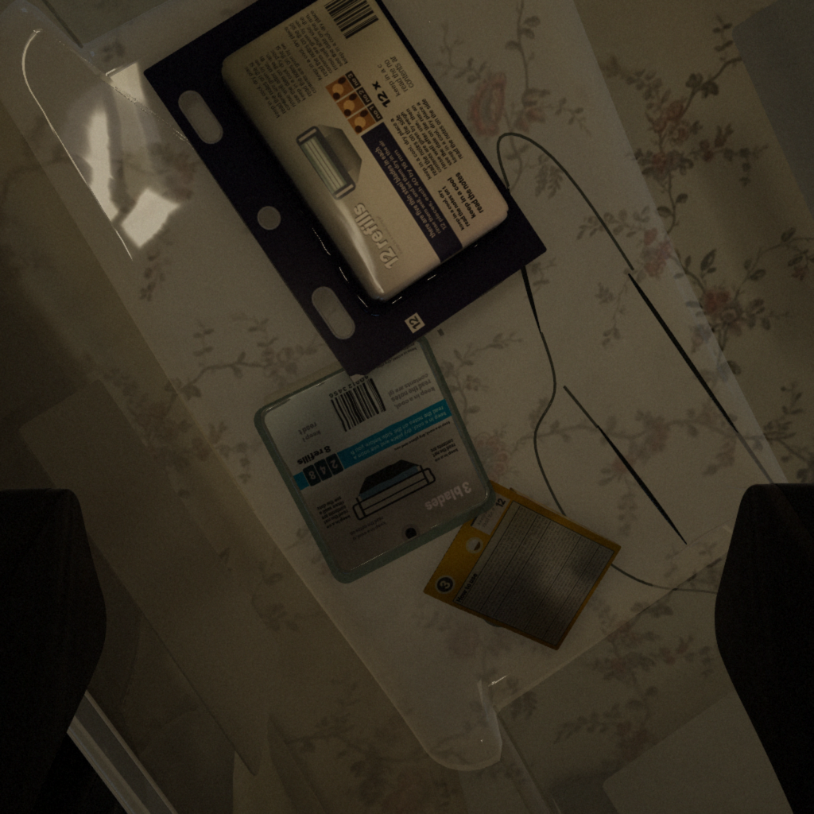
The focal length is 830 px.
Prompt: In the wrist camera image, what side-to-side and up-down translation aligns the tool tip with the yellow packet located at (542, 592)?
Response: right: 8.4 cm, down: 29.9 cm

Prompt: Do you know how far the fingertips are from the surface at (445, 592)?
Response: about 41.4 cm

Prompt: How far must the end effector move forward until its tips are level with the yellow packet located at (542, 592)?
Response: about 31.1 cm

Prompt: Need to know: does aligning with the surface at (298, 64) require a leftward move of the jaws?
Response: yes

